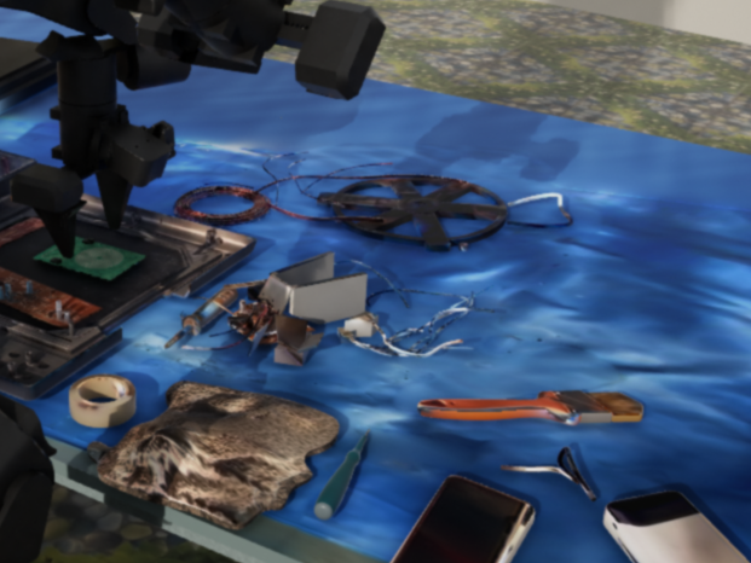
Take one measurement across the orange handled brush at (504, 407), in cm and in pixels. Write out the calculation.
Real size ≈ 18.9 cm
Edge pixels: (417, 407), (643, 407)
Apparent size = 643 − 417 = 226 px
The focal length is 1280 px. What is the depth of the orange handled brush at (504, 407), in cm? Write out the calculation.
Depth = focal length × real size ÷ apparent size = 1280 × 18.9 ÷ 226 = 107.0 cm
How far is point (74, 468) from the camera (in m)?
0.999
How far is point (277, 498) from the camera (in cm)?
94.8
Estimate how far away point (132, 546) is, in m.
1.999
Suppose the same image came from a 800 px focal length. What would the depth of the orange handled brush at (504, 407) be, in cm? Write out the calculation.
Depth = focal length × real size ÷ apparent size = 800 × 18.9 ÷ 226 = 66.9 cm
